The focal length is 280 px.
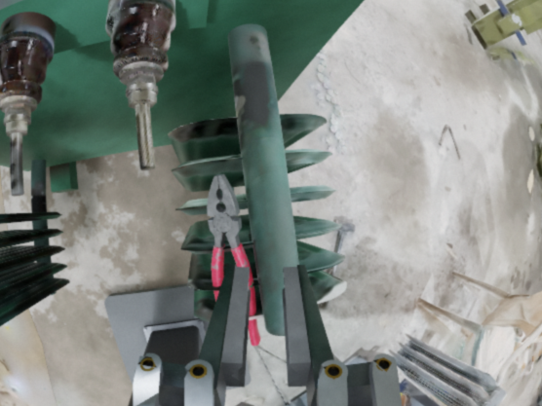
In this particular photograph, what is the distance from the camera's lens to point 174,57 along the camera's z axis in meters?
0.313

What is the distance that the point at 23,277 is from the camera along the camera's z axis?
1.356 feet

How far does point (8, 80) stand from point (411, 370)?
1143 mm

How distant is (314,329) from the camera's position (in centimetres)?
10.6

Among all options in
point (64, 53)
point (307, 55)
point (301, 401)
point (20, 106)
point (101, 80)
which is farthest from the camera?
point (301, 401)

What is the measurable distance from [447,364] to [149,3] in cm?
109.9

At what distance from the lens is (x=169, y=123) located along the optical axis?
0.584m

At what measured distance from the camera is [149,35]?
14.9cm

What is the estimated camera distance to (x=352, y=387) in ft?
0.260

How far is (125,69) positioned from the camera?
15.0 centimetres

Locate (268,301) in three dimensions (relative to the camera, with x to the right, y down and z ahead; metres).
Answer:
(-0.002, 0.103, 0.282)

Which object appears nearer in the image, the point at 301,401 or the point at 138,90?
the point at 138,90

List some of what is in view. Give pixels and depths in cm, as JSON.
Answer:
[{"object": "grey ribbed block", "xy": [438, 367], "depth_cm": 68.5}, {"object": "green radiator fins", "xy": [235, 138], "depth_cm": 35.1}, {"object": "olive boxy block", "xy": [515, 13], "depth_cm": 89.7}, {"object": "red handled pliers", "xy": [225, 224], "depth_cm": 26.9}, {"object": "beige chair", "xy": [520, 308], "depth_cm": 68.0}]

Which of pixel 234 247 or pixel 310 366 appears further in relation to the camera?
pixel 234 247

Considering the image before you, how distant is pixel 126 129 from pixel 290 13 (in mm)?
454

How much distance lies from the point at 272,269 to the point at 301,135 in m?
0.203

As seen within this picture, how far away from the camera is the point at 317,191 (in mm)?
311

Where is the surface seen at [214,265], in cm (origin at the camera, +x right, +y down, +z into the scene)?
(-5.8, 6.5, 28.4)
